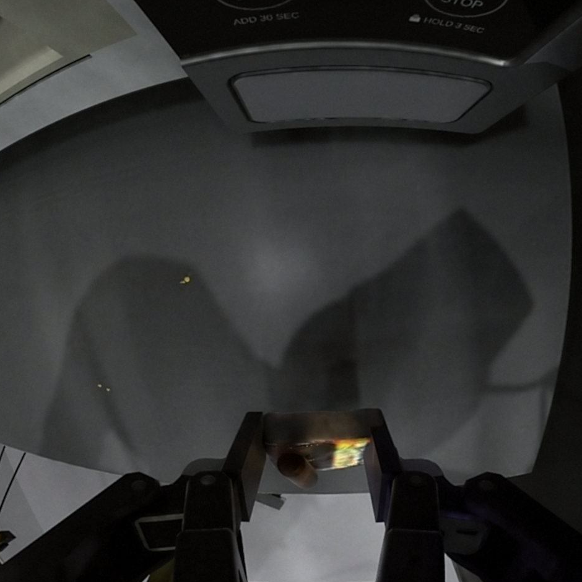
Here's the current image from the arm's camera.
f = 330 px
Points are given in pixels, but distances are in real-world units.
How far is the spot at (430, 217) away from the spot at (256, 205)? Don't use digits.
Answer:
Eight centimetres.
Checking: how far is the spot at (467, 391) from my camera right now? Don't use digits.
Answer:
Fifteen centimetres.
The spot at (430, 217) vs the spot at (437, 23): how much deeper into the scene is the first? Don't use digits.
Answer:
Nine centimetres.
The spot at (565, 158) closer than 6.4 centimetres to the lens?
Answer:
No.
Depth of the spot at (256, 205) from the viewer? Don't use digits.
Answer:
Fifteen centimetres.
depth of the spot at (506, 468)
Don't use digits.
Answer:
Fifteen centimetres.
The spot at (506, 468) to the spot at (437, 23), how far? Don't use digits.
Answer:
Twenty-two centimetres.
How far is the spot at (415, 260) from me, looking through this camera? Don't use digits.
Answer:
Fourteen centimetres.
